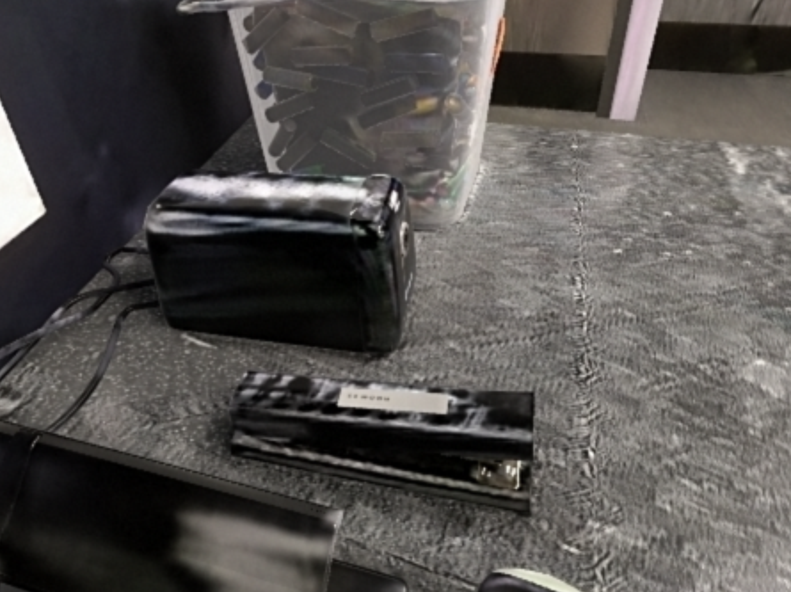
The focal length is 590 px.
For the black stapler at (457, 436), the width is 2 inches.
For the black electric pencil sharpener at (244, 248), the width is 5 inches.
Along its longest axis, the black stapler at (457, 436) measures 6 inches.
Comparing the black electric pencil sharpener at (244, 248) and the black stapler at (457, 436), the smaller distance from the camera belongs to the black stapler.
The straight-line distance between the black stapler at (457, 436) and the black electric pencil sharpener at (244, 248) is 7 inches.
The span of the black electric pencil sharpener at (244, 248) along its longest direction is 7 inches.
